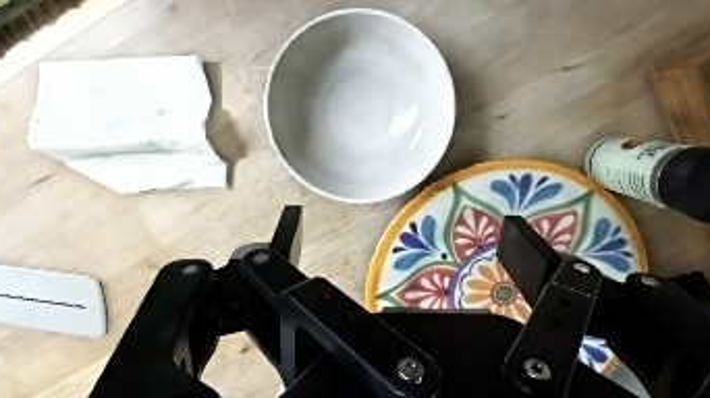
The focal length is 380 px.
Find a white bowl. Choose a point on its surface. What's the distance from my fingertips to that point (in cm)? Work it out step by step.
Where the fingertips would meet: at (399, 217), depth: about 17.3 cm
White bowl: at (380, 75), depth: about 31.9 cm
Forward = object depth - fingertip depth = 31.9 - 17.3 = 14.6 cm
Right of the fingertips: about -0.5 cm
Down from the fingertips: about -10.7 cm
Distance = sqrt(forward^2 + right^2 + down^2) = sqrt(14.6^2 + (-0.5)^2 + (-10.7)^2) = 18.1 cm
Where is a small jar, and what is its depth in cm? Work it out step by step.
Position in the image: (627, 166)
Edges: (624, 194), (643, 138)
Apparent size = sqrt((643 - 624)^2 + (194 - 138)^2) = 59 px
Real size: about 4.6 cm
Distance = focal length * real size / apparent size = 380 * 4.6 / 59 = 29.6 cm
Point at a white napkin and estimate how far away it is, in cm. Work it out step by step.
Position in the image: (98, 119)
Edges: (29, 129), (205, 121)
Apparent size = sqrt((205 - 29)^2 + (129 - 121)^2) = 176 px
Real size: about 13.9 cm
Distance = focal length * real size / apparent size = 380 * 13.9 / 176 = 30.0 cm
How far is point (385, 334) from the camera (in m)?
0.08
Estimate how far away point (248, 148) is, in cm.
33.9
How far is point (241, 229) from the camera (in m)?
0.35
